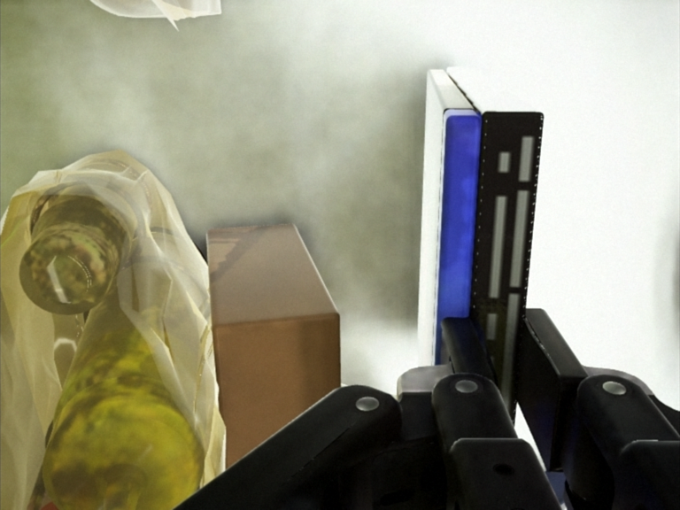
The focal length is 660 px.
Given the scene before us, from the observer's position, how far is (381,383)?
0.36 metres

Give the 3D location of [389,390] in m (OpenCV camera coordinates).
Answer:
(0.027, 0.073, 0.359)

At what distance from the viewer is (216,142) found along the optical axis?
0.30 metres

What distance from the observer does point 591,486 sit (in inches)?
4.75

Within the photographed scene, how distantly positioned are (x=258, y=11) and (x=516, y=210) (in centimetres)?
18.5

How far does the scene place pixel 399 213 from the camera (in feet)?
1.08

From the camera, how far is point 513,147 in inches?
5.54

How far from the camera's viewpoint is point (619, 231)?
1.174ft

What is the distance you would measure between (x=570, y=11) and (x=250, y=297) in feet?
0.69

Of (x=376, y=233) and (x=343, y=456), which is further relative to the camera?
(x=376, y=233)

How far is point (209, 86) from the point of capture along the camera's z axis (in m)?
0.29

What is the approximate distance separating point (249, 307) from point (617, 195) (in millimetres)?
223

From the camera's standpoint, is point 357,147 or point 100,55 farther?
point 357,147

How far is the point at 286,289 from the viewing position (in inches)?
9.40

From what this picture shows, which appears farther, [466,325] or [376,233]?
[376,233]

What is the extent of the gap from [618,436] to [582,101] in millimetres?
260

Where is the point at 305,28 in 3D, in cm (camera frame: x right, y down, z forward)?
(-1.5, -10.0, 29.2)
